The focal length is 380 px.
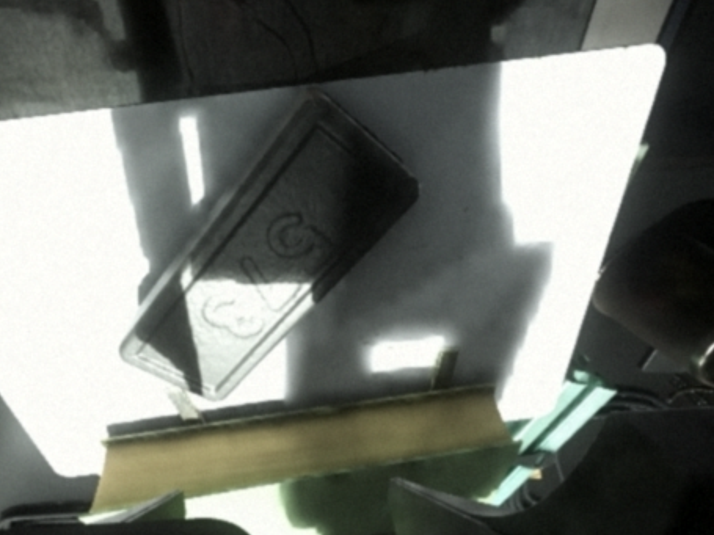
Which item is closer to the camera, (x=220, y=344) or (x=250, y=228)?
(x=250, y=228)

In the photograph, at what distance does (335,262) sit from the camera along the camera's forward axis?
0.14 m

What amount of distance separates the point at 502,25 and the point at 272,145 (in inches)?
47.56

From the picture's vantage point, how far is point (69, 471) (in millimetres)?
206

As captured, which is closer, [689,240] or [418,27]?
[689,240]

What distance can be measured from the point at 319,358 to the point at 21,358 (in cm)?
14.5

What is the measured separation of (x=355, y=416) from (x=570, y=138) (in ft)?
0.53

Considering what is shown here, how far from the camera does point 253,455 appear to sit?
0.19 meters

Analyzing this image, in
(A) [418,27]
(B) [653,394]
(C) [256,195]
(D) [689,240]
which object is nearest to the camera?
(C) [256,195]

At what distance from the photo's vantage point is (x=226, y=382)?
15.4cm

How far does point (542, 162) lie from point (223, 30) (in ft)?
3.41

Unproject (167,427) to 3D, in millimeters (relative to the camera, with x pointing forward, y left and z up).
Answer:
(202, 110, -89)

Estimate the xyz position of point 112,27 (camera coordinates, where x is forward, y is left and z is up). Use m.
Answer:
(0.851, 0.632, 0.610)

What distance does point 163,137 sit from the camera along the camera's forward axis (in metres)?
0.13

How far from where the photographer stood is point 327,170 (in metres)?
0.12

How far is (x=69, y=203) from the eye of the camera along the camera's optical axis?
0.429 ft

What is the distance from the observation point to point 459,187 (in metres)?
0.16
